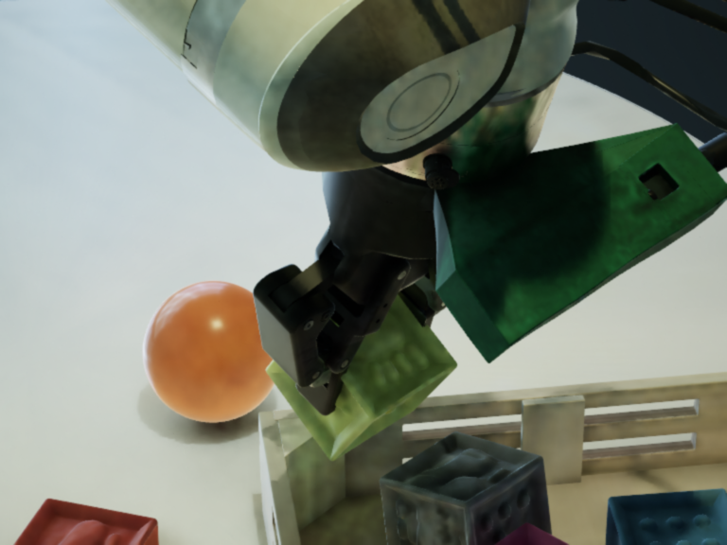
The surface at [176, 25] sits 2.7 ft from the camera.
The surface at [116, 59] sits 5.2 ft from the camera.
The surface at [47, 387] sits 4.1 ft from the camera.
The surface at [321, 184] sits 4.7 ft from the camera.
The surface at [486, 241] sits 3.0 ft from the camera.
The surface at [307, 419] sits 3.6 ft from the camera.
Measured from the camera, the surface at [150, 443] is 3.9 ft away.
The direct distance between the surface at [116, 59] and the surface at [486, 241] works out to 2.4 ft.
